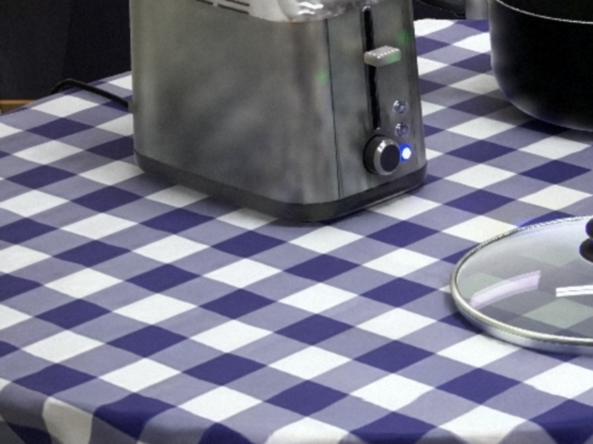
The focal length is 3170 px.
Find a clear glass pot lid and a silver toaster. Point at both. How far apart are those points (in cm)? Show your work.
Clear glass pot lid: at (571, 271), depth: about 226.0 cm
Silver toaster: at (325, 67), depth: about 240.7 cm
Difference in the image plane: about 23.5 cm
Depth difference = 240.7 - 226.0 = 14.7 cm
Straight-line distance = sqrt(difference in the image plane^2 + depth difference^2) = sqrt(23.5^2 + 14.7^2) = 27.7 cm
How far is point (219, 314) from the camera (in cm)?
228.5
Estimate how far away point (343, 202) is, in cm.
244.3
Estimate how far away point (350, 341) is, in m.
2.229
